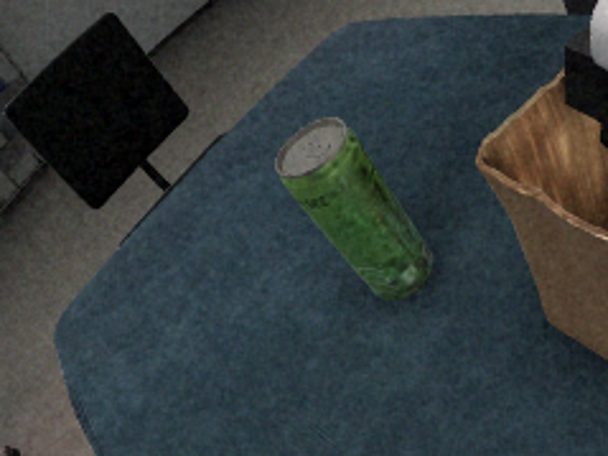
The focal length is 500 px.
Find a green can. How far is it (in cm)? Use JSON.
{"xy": [342, 184], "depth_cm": 30.6}
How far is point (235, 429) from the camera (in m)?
0.357
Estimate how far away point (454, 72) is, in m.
0.586
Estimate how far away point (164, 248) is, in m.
0.611
